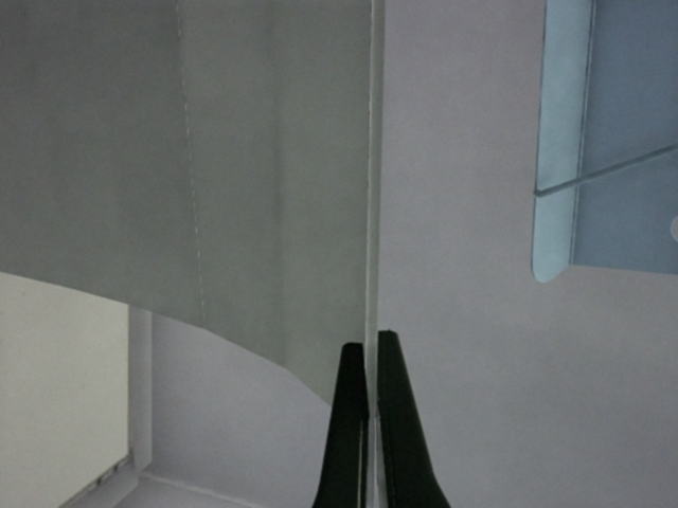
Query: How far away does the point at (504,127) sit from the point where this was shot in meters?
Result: 0.687 meters
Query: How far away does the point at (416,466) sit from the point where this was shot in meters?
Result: 0.103 meters
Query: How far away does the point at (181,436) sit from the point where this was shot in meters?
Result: 0.897 meters
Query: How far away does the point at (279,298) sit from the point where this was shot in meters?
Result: 0.167 meters
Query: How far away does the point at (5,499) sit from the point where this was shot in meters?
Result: 0.676 meters
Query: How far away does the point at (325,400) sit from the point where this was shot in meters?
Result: 0.161 meters
